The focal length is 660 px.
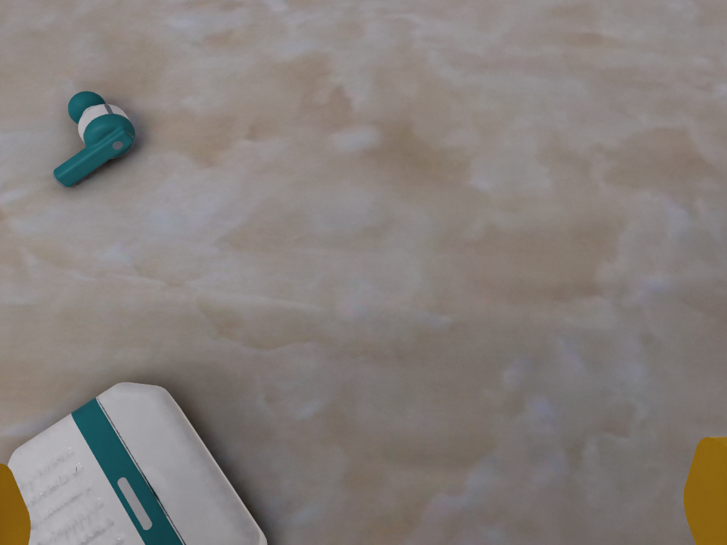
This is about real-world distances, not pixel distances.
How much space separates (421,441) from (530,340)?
4.5cm

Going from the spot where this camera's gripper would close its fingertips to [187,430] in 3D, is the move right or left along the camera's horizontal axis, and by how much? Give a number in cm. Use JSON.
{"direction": "left", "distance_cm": 4.2}

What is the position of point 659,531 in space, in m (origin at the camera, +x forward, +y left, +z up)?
(0.168, -0.075, -0.066)

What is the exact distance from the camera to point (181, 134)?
23.3cm

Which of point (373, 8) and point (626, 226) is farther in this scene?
point (373, 8)

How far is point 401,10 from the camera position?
264 millimetres

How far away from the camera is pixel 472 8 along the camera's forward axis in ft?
0.869

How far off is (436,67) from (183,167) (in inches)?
3.98

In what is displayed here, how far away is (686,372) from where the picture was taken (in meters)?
0.189

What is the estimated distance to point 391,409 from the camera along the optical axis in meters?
0.184

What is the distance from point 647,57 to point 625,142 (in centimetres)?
4.5

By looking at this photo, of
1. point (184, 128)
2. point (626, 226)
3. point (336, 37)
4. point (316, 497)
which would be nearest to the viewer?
point (316, 497)

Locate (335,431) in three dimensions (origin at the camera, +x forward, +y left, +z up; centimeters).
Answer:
(18.1, 0.8, -4.4)

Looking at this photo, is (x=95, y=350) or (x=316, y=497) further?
(x=95, y=350)

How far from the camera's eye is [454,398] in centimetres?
18.5

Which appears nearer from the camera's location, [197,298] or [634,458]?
[634,458]

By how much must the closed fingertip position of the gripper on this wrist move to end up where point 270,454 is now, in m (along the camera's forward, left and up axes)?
(0.086, 0.024, -0.020)

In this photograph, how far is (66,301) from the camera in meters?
0.200

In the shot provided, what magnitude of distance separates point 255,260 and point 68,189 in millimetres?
71

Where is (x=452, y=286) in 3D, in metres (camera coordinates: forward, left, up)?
(0.203, -0.027, -0.004)

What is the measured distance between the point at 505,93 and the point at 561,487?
14.0 centimetres

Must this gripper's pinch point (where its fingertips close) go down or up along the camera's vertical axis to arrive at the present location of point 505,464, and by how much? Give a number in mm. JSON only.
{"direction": "down", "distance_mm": 22}

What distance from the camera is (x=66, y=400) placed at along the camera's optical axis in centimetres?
18.5

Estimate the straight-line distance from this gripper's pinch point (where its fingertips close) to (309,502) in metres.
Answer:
0.086

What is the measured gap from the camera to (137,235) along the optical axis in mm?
212

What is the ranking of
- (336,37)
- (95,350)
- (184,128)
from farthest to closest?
(336,37), (184,128), (95,350)

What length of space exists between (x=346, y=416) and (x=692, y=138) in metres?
0.156
